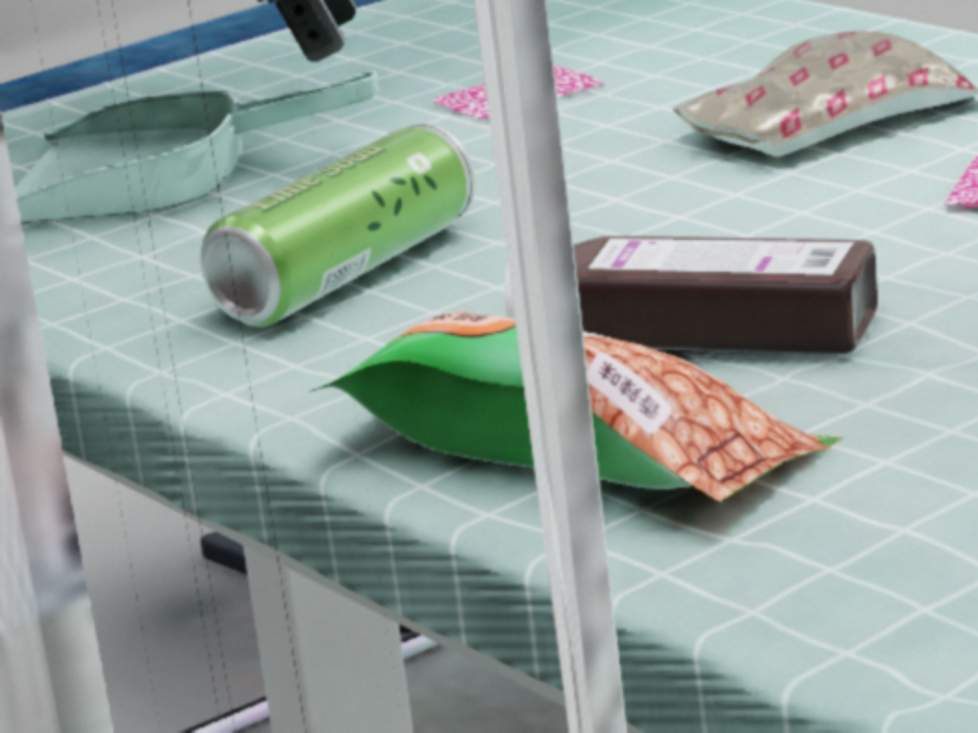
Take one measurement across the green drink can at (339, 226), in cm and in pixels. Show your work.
Real size ~ 5.4 cm
Opposite edges: (312, 172), (364, 273)
Size in the image = sqrt((364 - 312)**2 + (273 - 172)**2) = 114 px
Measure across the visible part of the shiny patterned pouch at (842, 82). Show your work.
Real size ~ 14.1 cm
Opposite edges: (693, 127), (936, 54)
Size in the image = sqrt((936 - 693)**2 + (127 - 54)**2) = 254 px
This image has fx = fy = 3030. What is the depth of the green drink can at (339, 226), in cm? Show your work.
Depth = focal length * real size / size in the image = 3030 * 5.4 / 114 = 143.5 cm
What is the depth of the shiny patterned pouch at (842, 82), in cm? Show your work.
Depth = focal length * real size / size in the image = 3030 * 14.1 / 254 = 168.2 cm
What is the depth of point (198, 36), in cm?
191.5
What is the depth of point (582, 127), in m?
1.657
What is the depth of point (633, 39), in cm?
180.8
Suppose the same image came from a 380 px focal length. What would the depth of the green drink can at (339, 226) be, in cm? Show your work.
Depth = focal length * real size / size in the image = 380 * 5.4 / 114 = 18.0 cm
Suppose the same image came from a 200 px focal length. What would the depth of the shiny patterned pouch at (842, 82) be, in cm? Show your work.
Depth = focal length * real size / size in the image = 200 * 14.1 / 254 = 11.1 cm
